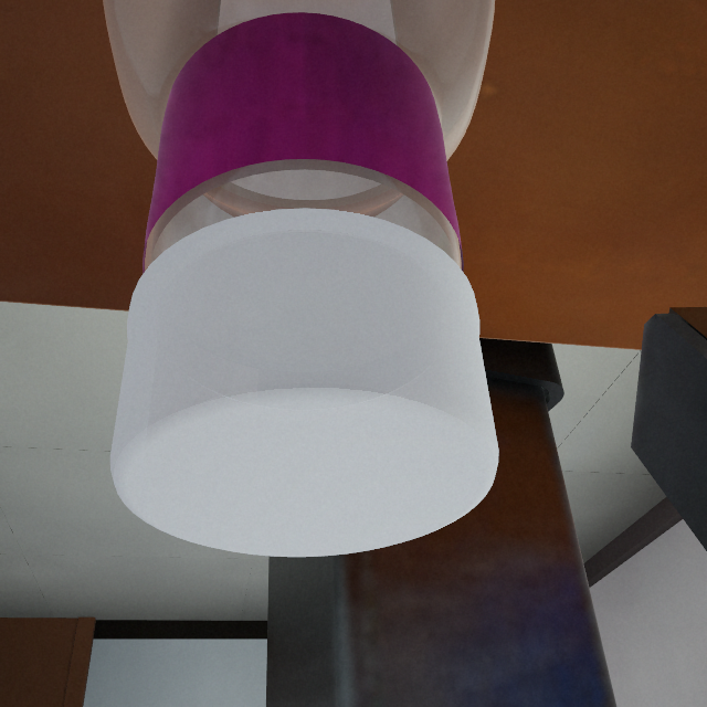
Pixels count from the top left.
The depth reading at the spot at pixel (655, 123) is 28.9 cm.
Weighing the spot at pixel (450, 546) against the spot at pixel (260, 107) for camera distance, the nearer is the spot at pixel (260, 107).
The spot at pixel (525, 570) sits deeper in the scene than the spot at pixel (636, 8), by 11.7 cm.
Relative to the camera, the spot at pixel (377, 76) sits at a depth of 8.8 cm.
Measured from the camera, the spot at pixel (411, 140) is 8.5 cm away.
